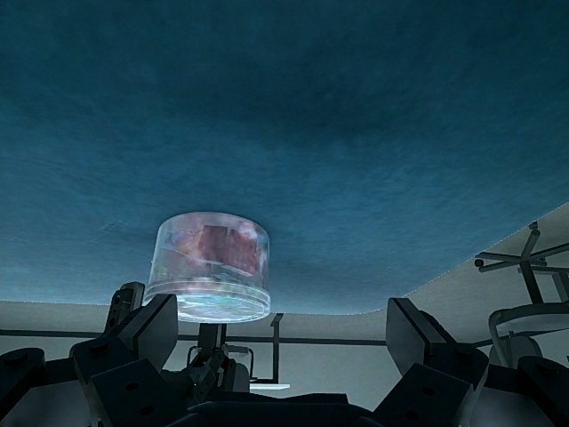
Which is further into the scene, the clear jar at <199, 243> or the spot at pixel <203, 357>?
spot at pixel <203, 357>
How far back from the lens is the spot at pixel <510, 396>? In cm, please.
8.7
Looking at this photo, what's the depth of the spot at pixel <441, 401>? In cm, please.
6.9
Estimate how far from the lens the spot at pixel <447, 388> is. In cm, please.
7.3
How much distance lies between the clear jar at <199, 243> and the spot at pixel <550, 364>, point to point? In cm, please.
21.3
